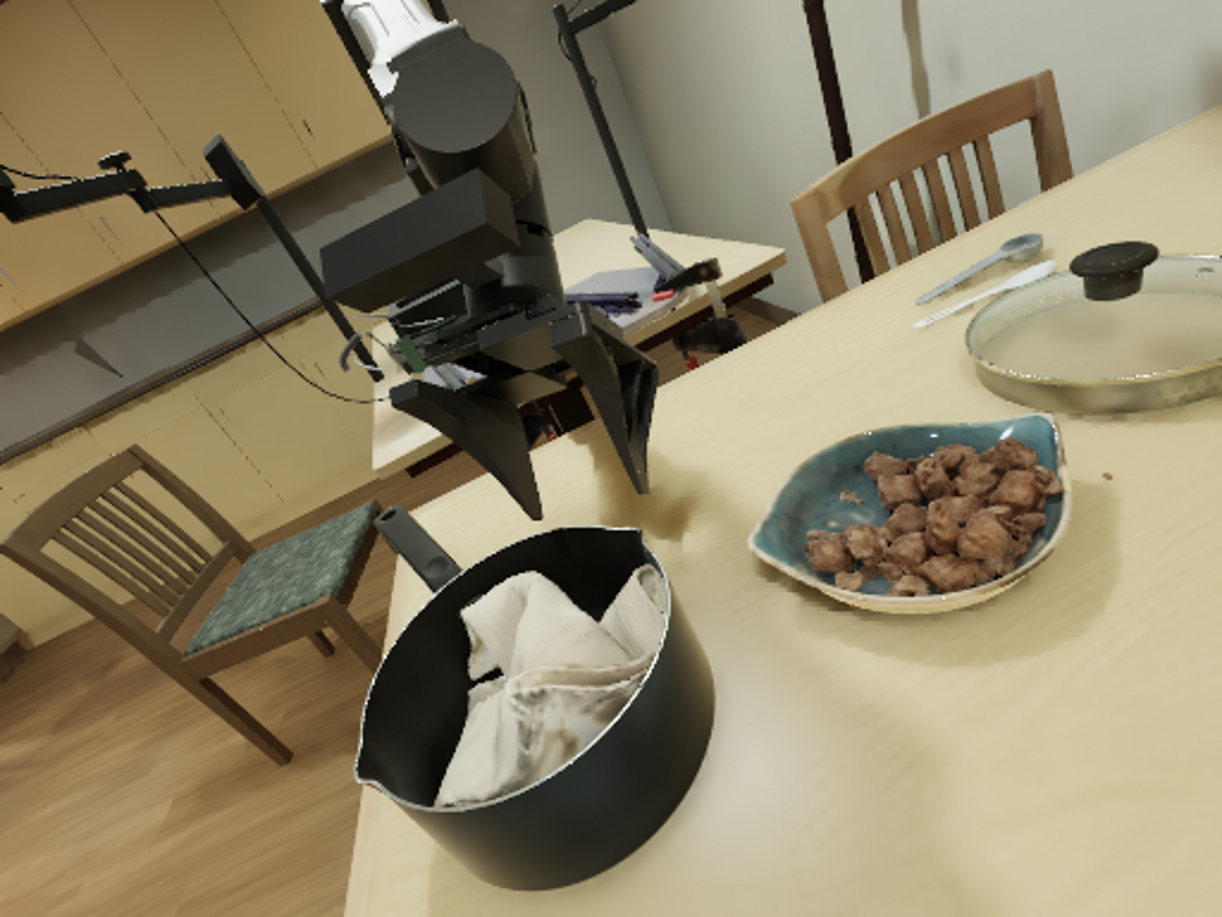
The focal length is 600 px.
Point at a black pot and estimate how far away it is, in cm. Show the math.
Pixel: (411, 765)
Edges: (521, 890), (552, 530)
Size in the image = sqrt((552 - 521)^2 + (890 - 530)^2) = 361 px
Actual size: about 21.9 cm
Distance = focal length * actual size / size in the image = 600 * 21.9 / 361 = 36.4 cm
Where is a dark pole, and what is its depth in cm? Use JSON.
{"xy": [826, 72], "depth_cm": 129.5}
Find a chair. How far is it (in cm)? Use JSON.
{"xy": [258, 598], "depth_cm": 154.2}
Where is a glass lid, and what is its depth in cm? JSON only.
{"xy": [1118, 354], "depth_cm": 43.3}
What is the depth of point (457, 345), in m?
0.312
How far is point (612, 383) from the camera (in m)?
0.310
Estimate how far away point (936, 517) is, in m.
0.370
